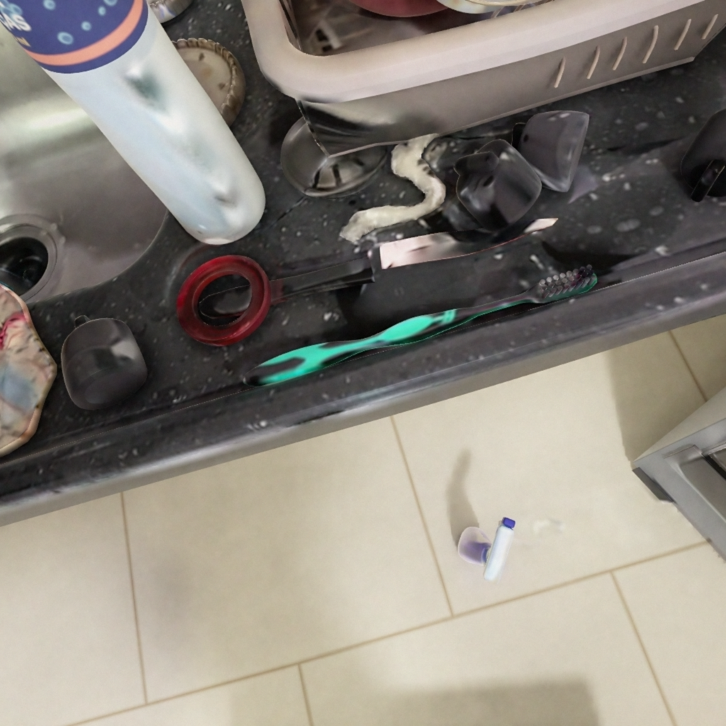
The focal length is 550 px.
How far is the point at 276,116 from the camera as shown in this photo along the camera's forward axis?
1.220 ft

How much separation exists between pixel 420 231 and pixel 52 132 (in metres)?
0.44

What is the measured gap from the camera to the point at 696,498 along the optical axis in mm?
941

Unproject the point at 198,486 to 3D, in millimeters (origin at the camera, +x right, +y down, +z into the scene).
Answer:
(-362, 272, 1202)

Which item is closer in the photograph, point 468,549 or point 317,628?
point 468,549

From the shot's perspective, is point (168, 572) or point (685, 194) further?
point (168, 572)

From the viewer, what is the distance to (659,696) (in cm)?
96.6

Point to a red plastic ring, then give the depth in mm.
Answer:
(210,333), 316 mm

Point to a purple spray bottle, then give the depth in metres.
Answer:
(476,539), 0.919 metres

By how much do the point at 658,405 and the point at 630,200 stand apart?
949 millimetres

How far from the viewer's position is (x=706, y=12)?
0.958ft

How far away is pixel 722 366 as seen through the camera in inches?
44.77

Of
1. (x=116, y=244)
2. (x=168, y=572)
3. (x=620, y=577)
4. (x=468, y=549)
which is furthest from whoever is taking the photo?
(x=168, y=572)

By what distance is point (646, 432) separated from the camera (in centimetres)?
111.4

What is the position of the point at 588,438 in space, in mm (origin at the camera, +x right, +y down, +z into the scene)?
(463, 155, 1126)

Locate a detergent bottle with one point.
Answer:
[207, 177]

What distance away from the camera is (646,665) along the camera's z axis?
38.72 inches

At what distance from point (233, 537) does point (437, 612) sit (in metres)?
0.44

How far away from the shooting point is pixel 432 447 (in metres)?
1.16

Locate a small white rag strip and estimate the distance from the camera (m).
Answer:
(360,220), 0.327 m

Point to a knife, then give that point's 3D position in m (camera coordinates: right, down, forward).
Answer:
(420, 252), at (0.034, -0.065, 0.320)

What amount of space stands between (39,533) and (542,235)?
130.0cm
